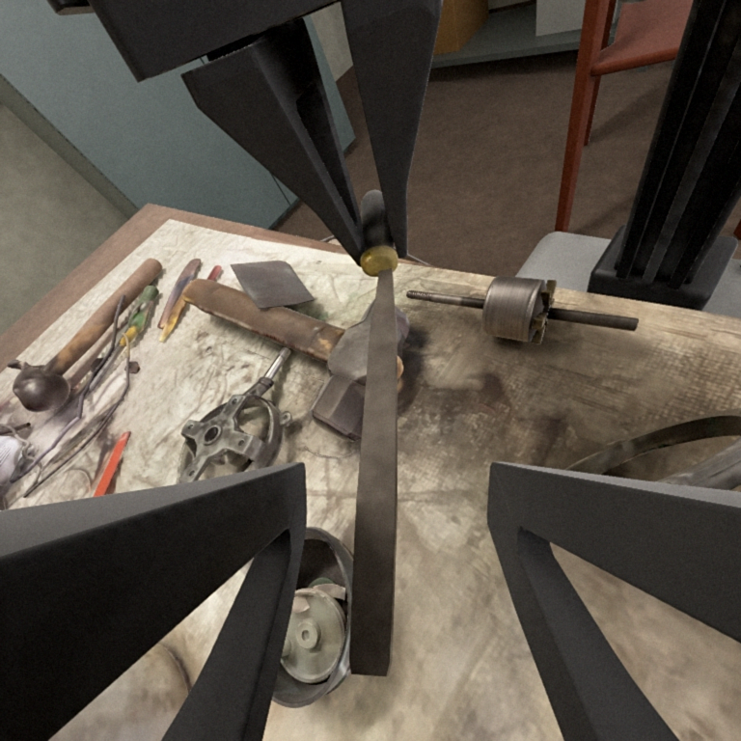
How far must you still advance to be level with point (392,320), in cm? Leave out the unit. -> 4.6
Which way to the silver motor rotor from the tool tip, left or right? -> right
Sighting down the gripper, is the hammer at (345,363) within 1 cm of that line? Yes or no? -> no
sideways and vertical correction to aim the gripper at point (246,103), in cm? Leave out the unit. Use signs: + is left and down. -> (3.6, -8.7)
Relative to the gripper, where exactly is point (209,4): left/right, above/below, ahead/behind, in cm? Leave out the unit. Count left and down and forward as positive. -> (3.9, -10.0, 1.4)
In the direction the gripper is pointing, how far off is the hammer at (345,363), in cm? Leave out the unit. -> 17.3
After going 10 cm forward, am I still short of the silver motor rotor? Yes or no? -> yes
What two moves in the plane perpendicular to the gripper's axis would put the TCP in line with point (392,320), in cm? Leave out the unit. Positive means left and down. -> (-0.1, -3.5)
